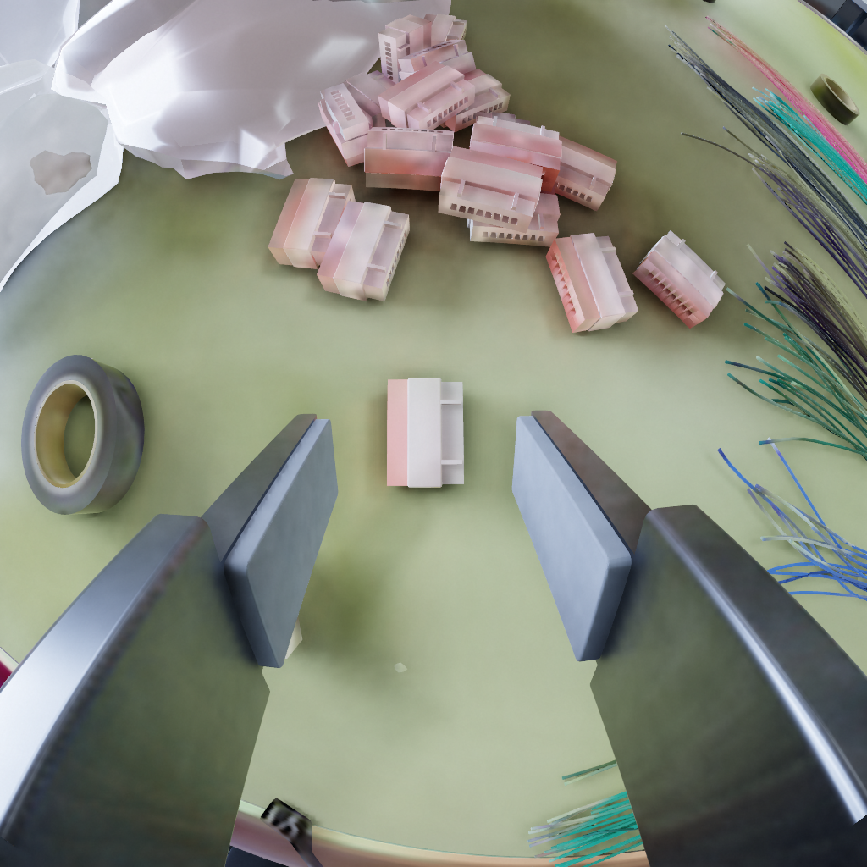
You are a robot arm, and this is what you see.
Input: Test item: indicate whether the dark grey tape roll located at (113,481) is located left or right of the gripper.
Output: left
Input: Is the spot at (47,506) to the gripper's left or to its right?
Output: left
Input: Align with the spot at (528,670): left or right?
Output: right
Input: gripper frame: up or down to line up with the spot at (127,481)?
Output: down
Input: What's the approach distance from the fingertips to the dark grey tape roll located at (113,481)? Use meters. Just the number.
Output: 0.025
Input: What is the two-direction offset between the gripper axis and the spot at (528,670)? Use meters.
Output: 0.034 right and 0.082 down
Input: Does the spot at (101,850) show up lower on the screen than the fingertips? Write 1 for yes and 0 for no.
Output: 1
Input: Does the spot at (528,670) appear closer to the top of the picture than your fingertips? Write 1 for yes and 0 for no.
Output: 0
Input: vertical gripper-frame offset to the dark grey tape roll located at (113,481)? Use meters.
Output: 0.021 down
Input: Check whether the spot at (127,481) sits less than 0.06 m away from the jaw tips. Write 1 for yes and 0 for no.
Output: 0
